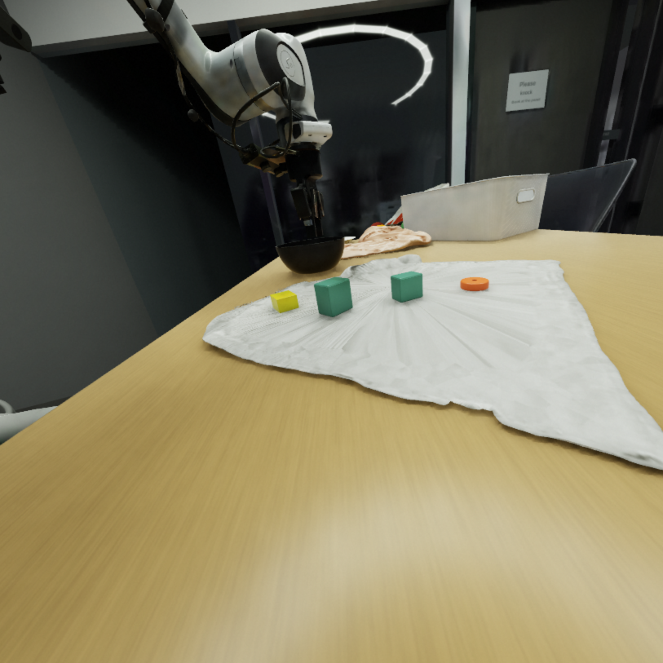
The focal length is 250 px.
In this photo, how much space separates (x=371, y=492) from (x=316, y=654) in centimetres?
4.9

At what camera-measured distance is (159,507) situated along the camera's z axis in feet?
0.450

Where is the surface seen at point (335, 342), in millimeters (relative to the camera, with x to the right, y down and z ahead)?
(8, 6, 253)

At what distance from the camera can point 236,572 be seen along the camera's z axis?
0.351 feet

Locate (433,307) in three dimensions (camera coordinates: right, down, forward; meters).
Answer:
(0.128, -0.035, 0.293)

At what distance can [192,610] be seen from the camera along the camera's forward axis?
0.101m

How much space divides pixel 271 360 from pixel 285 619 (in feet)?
0.550

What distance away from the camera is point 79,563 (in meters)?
0.123

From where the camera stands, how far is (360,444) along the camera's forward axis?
0.146 metres

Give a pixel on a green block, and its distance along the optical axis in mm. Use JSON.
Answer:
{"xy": [335, 303], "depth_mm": 309}

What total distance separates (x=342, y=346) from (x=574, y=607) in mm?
189

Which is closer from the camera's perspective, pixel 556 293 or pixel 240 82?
pixel 556 293

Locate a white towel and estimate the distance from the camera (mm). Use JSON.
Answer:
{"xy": [521, 317], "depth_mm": 236}

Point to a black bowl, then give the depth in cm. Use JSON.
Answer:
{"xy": [289, 253], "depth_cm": 54.8}

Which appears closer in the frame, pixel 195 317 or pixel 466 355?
pixel 466 355

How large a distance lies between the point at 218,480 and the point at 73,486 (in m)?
0.083

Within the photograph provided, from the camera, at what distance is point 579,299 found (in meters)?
0.256

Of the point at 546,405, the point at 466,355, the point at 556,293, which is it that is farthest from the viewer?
the point at 556,293

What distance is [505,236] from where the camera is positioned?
0.658 metres

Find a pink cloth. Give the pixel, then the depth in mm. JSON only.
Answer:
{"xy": [369, 244], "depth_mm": 796}

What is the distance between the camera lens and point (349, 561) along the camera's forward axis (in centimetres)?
10.2

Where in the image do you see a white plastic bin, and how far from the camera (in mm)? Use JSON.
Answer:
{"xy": [458, 204], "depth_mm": 686}
